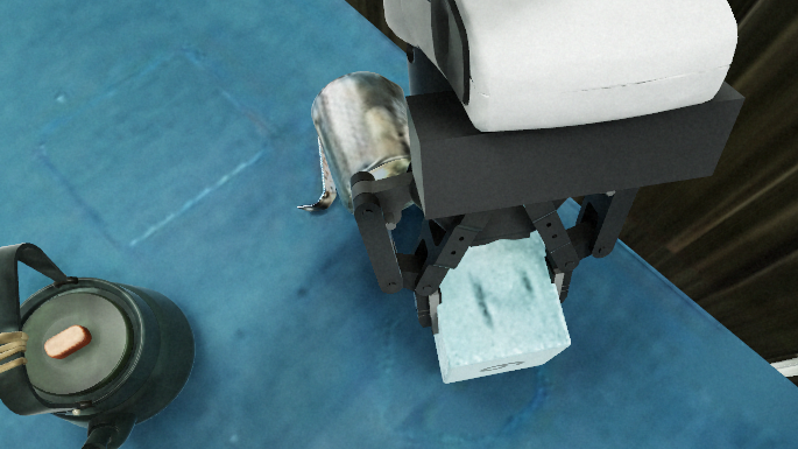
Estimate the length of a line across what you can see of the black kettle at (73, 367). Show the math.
Physical size ≈ 7.9 cm
Edges: (55, 416), (107, 280)
Size in pixels = sqrt((107 - 55)^2 + (416 - 280)^2) = 146 px
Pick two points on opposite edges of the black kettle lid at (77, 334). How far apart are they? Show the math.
Physical size ≈ 6.0 cm
Edges: (74, 292), (83, 395)
Size in pixels = sqrt((83 - 74)^2 + (395 - 292)^2) = 103 px
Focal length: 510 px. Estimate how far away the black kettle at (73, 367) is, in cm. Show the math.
Depth = focal length * physical size / size in pixels = 510 * 7.9 / 146 = 27.6 cm
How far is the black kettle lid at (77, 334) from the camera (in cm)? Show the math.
Depth = focal length * physical size / size in pixels = 510 * 6.0 / 103 = 29.7 cm
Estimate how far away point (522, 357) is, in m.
0.28
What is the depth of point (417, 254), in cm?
27.2
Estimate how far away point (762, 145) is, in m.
0.51
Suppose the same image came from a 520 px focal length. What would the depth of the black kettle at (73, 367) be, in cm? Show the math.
Depth = focal length * physical size / size in pixels = 520 * 7.9 / 146 = 28.1 cm
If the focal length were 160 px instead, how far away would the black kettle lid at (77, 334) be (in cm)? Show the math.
Depth = focal length * physical size / size in pixels = 160 * 6.0 / 103 = 9.3 cm
